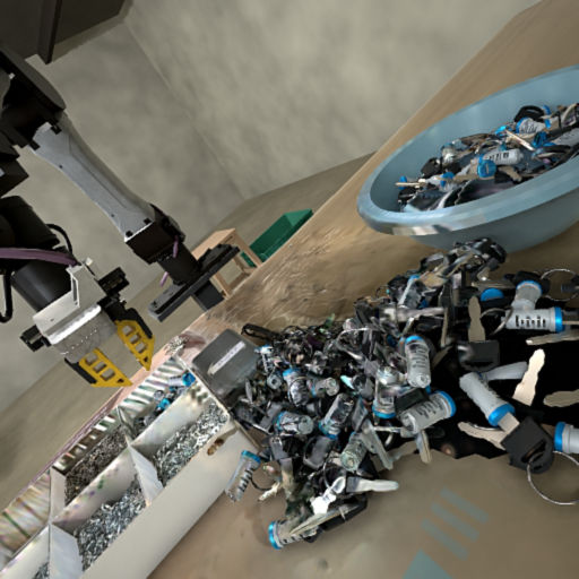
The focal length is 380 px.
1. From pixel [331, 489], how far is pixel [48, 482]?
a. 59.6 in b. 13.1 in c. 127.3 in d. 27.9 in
b
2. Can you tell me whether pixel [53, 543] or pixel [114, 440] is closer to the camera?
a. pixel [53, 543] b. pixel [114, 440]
a
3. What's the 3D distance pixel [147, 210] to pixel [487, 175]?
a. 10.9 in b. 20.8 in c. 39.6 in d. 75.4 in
b
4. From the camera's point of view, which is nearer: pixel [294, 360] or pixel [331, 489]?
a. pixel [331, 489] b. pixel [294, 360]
a
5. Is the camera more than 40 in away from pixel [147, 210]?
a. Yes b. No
b
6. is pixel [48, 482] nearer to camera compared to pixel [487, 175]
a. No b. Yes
a
